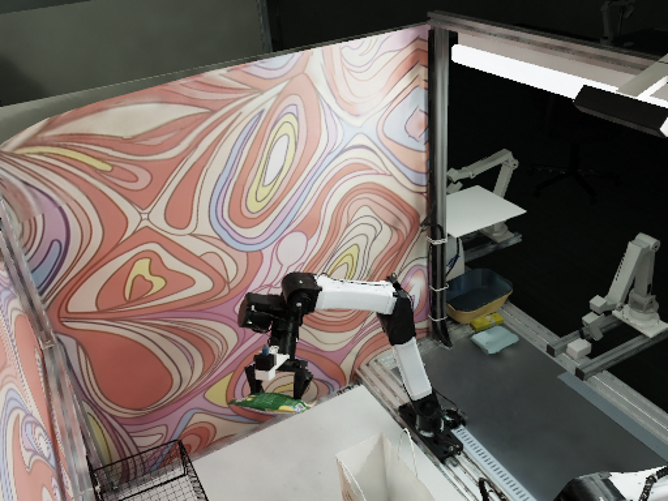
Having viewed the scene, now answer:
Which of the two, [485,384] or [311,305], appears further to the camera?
[485,384]

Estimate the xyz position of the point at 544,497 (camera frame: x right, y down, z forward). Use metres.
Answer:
(0.482, 0.566, 1.429)

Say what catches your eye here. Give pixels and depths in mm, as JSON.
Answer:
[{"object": "green snack bag", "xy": [290, 406], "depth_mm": 1227}, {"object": "paper bag", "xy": [367, 480], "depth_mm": 1324}, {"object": "plastic basket", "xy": [479, 295], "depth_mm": 2088}, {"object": "small yellow block", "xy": [479, 325], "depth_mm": 1942}, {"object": "pale blue packet", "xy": [500, 342], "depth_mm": 1864}]

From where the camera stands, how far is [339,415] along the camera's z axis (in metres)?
1.69

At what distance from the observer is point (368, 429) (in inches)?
64.43

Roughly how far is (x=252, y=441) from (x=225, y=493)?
0.17 m

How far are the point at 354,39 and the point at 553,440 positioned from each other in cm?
109.3

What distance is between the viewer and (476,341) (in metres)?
1.89

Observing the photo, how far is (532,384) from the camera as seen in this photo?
5.705ft

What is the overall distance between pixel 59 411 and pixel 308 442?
0.68 m

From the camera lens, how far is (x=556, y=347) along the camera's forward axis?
1.81 metres

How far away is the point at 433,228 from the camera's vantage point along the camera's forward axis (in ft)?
5.63

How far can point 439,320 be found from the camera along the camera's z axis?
6.133 feet

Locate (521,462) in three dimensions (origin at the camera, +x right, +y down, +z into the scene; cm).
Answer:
(45.5, 51.5, 151.7)

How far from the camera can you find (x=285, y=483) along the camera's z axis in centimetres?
151.2

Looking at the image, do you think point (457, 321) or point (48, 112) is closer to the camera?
point (48, 112)

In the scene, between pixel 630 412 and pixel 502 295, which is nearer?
pixel 630 412

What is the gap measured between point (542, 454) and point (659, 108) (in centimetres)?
94.7
